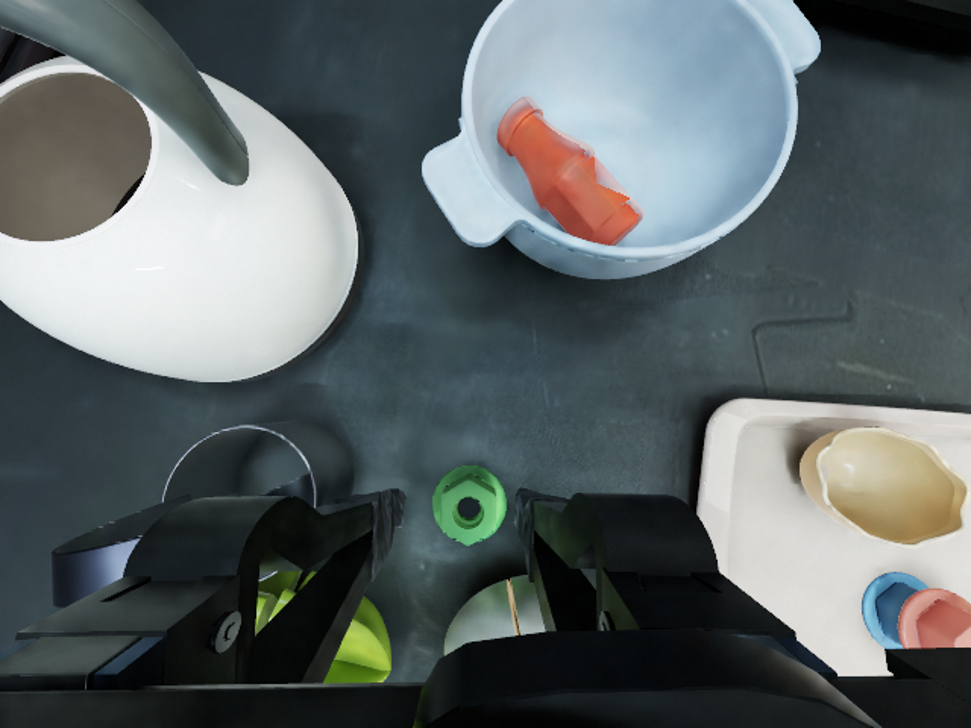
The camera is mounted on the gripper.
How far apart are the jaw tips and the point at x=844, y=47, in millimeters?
The fingertips are 326 millimeters from the point at x=844, y=47.
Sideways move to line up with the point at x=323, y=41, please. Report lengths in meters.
0.080 meters to the left, more or less.
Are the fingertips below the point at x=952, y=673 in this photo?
Nope.
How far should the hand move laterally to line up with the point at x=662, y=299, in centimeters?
10.1 centimeters to the right to line up with the point at x=662, y=299.
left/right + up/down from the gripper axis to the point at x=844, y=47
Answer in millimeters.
In the gripper's own frame, pointing the fingers straight at the point at x=844, y=47 calls for a shift of 216 millimeters to the right and 244 millimeters up.
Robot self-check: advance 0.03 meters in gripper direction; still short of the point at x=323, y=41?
Nope.
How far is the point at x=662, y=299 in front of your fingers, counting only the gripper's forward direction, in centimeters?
About 1.8 centimeters along the axis.
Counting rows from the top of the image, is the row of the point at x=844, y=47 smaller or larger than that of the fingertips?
The row number is smaller for the point at x=844, y=47.
